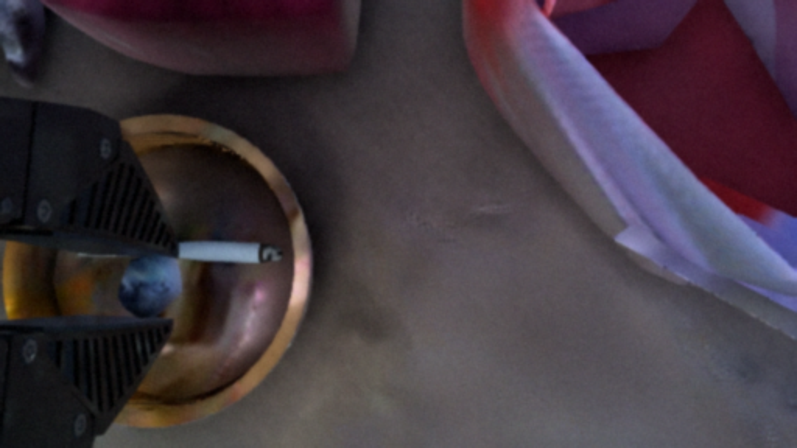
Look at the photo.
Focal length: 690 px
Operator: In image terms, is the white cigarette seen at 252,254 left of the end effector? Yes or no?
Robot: No
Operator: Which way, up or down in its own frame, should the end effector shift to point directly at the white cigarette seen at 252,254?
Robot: Up
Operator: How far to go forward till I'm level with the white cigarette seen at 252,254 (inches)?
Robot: 1.1 inches
